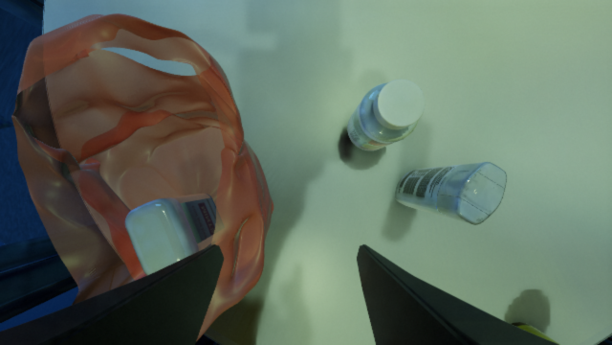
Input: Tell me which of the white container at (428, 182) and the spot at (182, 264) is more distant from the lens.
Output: white container at (428, 182)
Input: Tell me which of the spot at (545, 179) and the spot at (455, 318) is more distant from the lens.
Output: spot at (545, 179)
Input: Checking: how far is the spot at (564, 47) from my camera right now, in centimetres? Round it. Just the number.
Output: 29
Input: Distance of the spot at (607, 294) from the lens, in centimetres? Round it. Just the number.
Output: 28
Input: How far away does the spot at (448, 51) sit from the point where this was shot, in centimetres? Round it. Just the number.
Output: 29
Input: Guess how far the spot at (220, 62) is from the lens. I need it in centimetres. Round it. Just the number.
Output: 29
